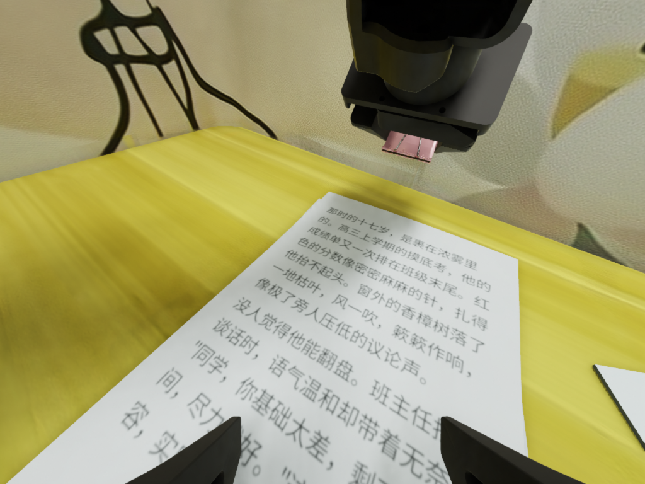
In this photo, of the surface at (112, 97) and the surface at (241, 391), the one closer to the camera is the surface at (241, 391).
Looking through the camera, the surface at (193, 411) is about 13 cm away.
From the surface at (555, 150) to the surface at (241, 391) it is 33 cm.
Relative to the camera, the surface at (215, 320) sits at a depth of 16 cm.
The actual distance between the surface at (62, 80) and the surface at (215, 320) is close to 36 cm.
The depth of the surface at (62, 80) is 28 cm.
